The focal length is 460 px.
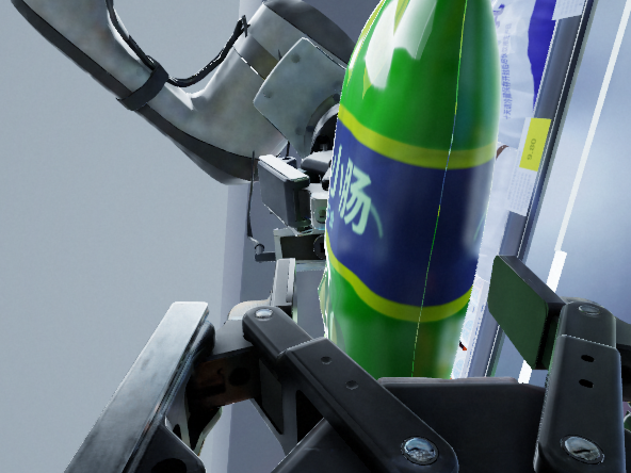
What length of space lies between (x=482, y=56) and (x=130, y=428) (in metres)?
0.10

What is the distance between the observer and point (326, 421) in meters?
0.09

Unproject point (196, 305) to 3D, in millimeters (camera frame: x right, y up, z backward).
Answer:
(-30, -18, -115)

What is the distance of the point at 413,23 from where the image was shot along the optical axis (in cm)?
10.1

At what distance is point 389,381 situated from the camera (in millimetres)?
98

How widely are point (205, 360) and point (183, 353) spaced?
0.57 inches

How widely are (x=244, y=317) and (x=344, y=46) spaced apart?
343 millimetres

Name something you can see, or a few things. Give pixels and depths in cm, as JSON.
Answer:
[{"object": "green sausage bag", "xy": [397, 223], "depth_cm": 11.3}]

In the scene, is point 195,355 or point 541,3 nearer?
point 195,355

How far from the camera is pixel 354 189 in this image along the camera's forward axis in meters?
0.13

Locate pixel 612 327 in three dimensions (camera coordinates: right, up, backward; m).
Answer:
(0.071, -0.022, -0.112)

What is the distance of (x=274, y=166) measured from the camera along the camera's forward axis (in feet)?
0.84

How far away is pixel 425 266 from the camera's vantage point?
0.12m

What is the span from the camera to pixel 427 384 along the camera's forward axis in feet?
0.32

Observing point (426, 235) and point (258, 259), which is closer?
point (426, 235)

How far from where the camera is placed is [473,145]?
103 mm

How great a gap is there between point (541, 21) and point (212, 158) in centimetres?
34.2

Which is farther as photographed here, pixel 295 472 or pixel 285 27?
pixel 285 27
